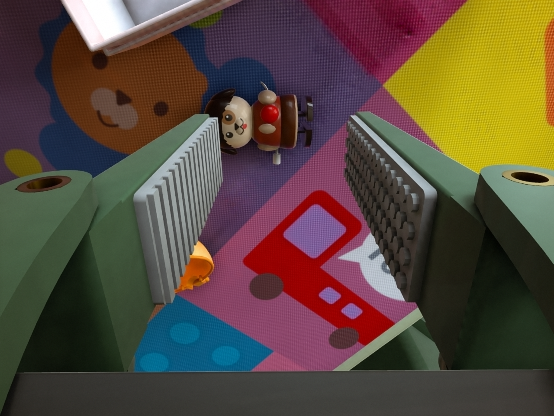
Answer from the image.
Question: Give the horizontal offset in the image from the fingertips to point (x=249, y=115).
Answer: 1.7cm to the left.

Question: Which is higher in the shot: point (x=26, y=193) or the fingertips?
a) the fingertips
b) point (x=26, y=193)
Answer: a

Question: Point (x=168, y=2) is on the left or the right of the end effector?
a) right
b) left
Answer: b

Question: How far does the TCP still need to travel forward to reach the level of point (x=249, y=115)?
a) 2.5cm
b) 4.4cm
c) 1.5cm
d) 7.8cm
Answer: d

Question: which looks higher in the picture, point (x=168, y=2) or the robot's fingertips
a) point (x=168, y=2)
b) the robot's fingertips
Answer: a

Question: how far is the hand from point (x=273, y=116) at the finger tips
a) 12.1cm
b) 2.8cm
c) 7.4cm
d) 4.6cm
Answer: c

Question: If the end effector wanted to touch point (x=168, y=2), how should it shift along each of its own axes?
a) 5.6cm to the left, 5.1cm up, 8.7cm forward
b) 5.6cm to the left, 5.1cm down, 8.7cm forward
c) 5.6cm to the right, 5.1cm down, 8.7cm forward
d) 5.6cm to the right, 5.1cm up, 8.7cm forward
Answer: a

